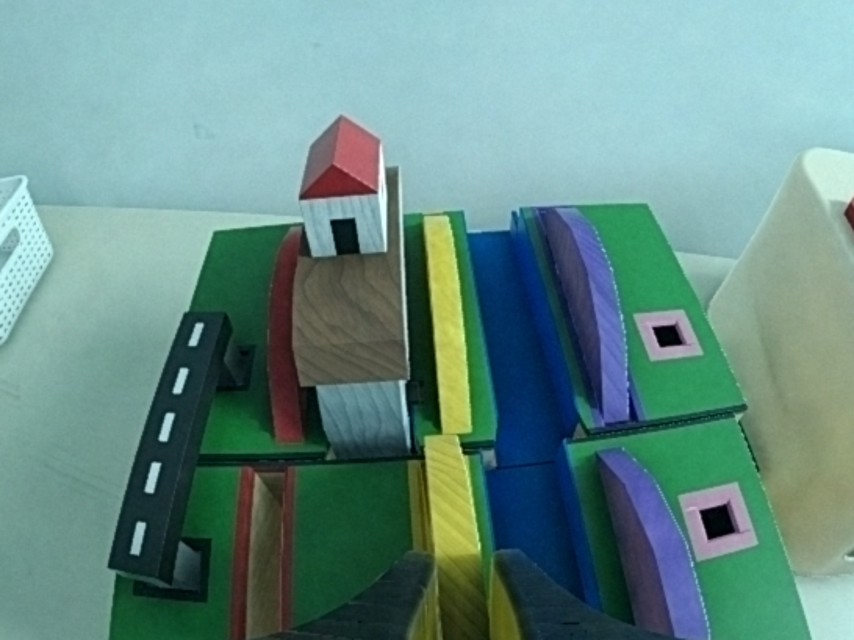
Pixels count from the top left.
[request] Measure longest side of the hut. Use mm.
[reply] approx. 44 millimeters
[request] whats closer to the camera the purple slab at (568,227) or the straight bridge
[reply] the straight bridge
